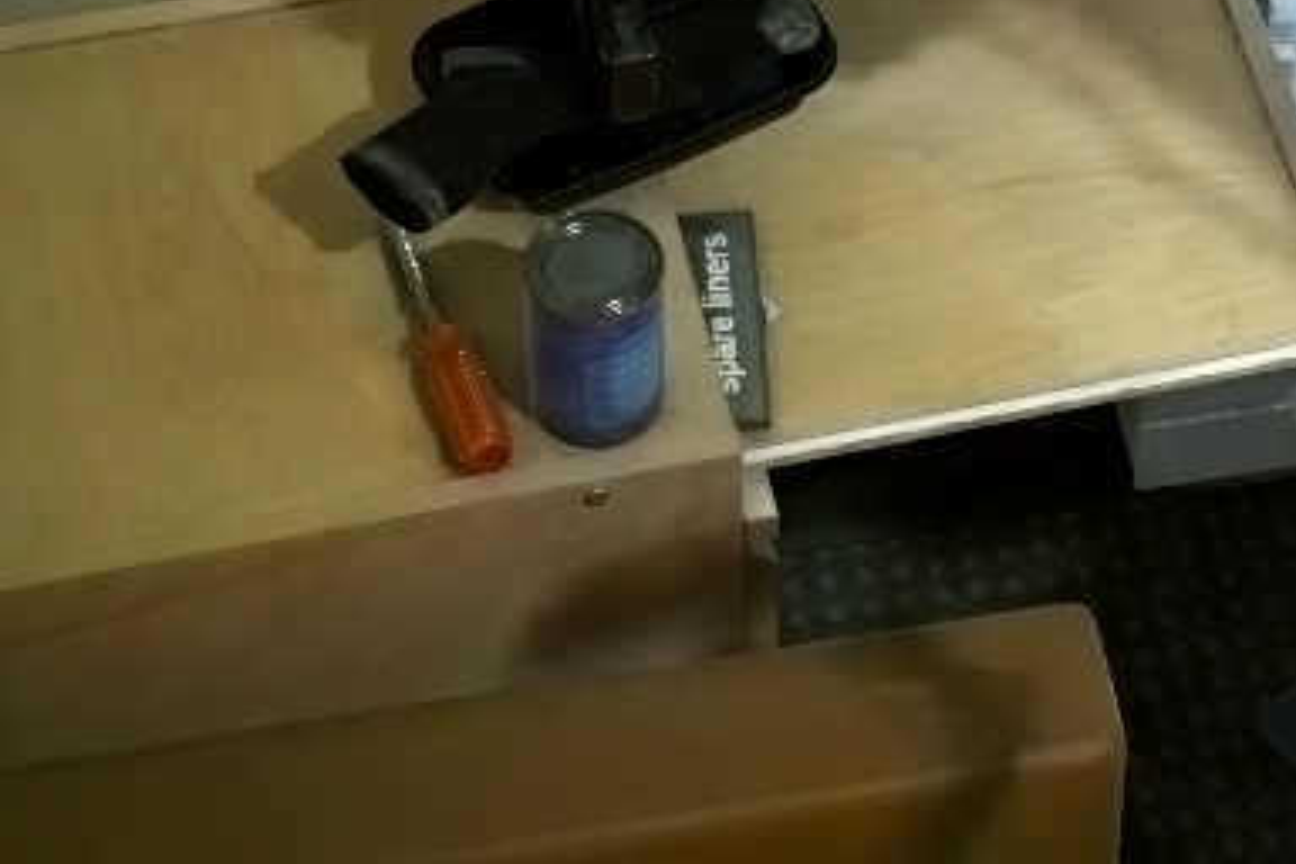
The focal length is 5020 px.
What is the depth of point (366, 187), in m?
2.718
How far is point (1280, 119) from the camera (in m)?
2.948
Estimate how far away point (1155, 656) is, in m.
3.532
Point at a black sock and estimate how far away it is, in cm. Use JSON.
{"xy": [477, 119], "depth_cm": 274.4}
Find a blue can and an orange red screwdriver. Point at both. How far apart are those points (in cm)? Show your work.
Blue can: pixel (605, 393), depth ≈ 267.1 cm
Orange red screwdriver: pixel (460, 396), depth ≈ 268.7 cm
Offset across the image ≈ 8.0 cm
Depth offset = 268.7 - 267.1 = 1.6 cm
Straight-line distance = √(offset across the image² + depth offset²) = √(8.0² + 1.6²) = 8.2 cm
